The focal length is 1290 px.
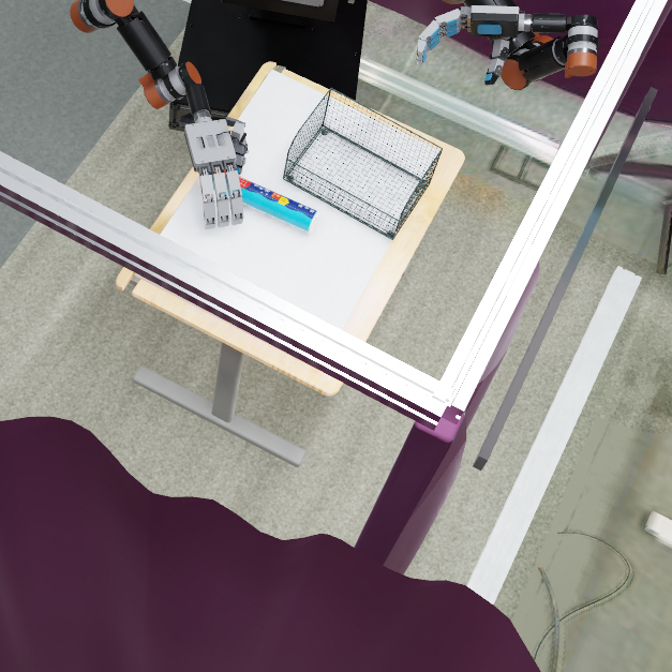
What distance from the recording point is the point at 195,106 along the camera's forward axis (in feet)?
10.188

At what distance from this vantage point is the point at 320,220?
10.511ft

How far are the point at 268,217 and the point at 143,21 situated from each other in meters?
0.560

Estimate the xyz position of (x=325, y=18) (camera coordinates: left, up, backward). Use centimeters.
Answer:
(2.9, 84.3, -339.6)

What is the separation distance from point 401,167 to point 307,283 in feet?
1.399

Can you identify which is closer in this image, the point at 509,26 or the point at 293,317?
the point at 293,317

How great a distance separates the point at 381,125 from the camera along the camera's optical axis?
3362 mm

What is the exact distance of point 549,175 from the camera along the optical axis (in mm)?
1635

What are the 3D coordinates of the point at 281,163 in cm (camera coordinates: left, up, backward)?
(13.9, 43.7, -326.4)

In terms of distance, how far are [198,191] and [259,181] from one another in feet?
0.513

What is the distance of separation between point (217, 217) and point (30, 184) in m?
1.642

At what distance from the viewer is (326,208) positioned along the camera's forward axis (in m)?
3.222

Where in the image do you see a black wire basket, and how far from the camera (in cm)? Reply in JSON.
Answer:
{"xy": [423, 184], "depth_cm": 319.2}

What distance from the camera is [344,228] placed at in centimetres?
320.2

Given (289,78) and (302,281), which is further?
(289,78)

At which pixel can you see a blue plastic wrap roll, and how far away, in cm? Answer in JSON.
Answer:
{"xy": [257, 198], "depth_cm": 314.5}

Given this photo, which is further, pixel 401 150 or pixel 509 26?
pixel 401 150

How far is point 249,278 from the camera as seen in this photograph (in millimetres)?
3101

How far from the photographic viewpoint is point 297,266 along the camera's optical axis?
3.135 metres
